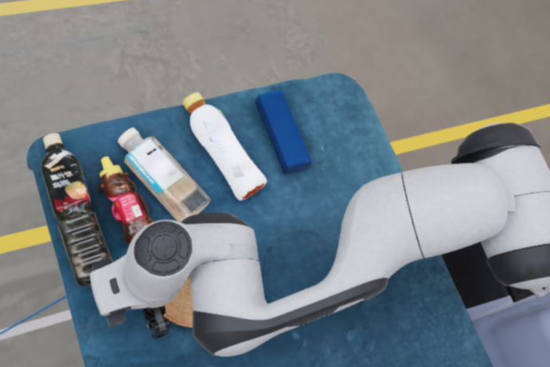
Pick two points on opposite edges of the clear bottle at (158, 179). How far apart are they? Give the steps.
Actual size: about 7.1 cm
Edge pixels: (148, 189), (177, 163)
Size in the image = sqrt((177 - 148)^2 + (189 - 163)^2) = 39 px
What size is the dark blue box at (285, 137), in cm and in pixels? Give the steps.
Actual size: about 17.0 cm
Edge pixels: (267, 92), (298, 170)
Size in the image = sqrt((298 - 267)^2 + (170 - 92)^2) = 84 px
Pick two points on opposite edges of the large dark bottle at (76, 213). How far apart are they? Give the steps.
Actual size: about 5.6 cm
Edge pixels: (57, 220), (90, 209)
Size in the image = sqrt((90 - 57)^2 + (220 - 209)^2) = 35 px
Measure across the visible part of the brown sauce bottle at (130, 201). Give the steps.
Actual size: about 5.7 cm
Edge pixels: (112, 211), (141, 196)
Size in the image = sqrt((141 - 112)^2 + (211 - 196)^2) = 33 px
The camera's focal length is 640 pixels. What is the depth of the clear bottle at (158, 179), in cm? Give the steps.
Distance from the camera = focal length * actual size / size in the image = 640 * 7.1 / 39 = 116.5 cm
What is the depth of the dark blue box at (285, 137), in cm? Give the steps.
Distance from the camera = focal length * actual size / size in the image = 640 * 17.0 / 84 = 129.5 cm
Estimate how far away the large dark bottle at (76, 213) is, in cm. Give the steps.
Distance from the camera = focal length * actual size / size in the image = 640 * 5.6 / 35 = 102.4 cm
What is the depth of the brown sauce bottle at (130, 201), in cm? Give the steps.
Distance from the camera = focal length * actual size / size in the image = 640 * 5.7 / 33 = 110.5 cm
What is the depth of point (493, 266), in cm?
82.3
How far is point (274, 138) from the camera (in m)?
1.268
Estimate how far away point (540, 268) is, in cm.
78.0
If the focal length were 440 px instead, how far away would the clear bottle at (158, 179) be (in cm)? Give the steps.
Distance from the camera = focal length * actual size / size in the image = 440 * 7.1 / 39 = 80.1 cm
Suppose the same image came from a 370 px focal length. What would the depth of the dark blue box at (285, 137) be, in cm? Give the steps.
Distance from the camera = focal length * actual size / size in the image = 370 * 17.0 / 84 = 74.9 cm
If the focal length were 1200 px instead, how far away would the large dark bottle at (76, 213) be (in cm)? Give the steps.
Distance from the camera = focal length * actual size / size in the image = 1200 * 5.6 / 35 = 192.0 cm
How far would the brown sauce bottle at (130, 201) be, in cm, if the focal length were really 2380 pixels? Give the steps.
Distance from the camera = focal length * actual size / size in the image = 2380 * 5.7 / 33 = 411.1 cm
